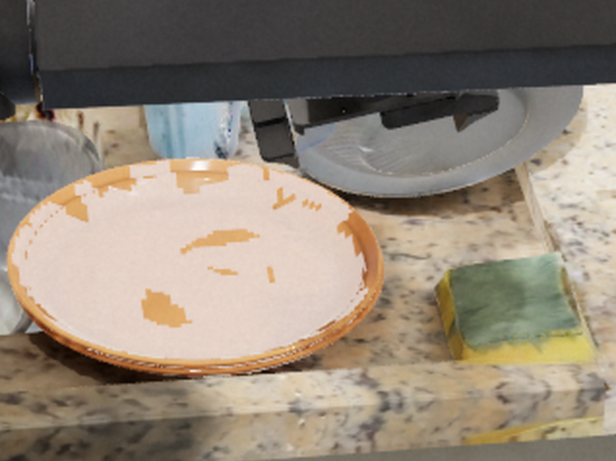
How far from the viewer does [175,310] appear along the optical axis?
246.0 cm

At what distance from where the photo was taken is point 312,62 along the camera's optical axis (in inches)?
72.24

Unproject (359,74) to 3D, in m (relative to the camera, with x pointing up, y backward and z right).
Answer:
(0.076, -1.842, 0.025)

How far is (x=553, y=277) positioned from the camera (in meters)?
2.467

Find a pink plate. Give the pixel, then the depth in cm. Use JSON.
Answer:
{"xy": [186, 252], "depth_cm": 251.7}

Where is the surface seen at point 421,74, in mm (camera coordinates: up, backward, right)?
(76, -1843, 56)

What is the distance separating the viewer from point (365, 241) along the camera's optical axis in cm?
250.8

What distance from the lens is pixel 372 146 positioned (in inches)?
104.51

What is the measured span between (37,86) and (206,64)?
9.6 centimetres

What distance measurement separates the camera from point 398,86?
1849mm

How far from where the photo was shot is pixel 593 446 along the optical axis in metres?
2.484

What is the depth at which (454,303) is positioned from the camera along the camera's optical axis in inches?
96.84
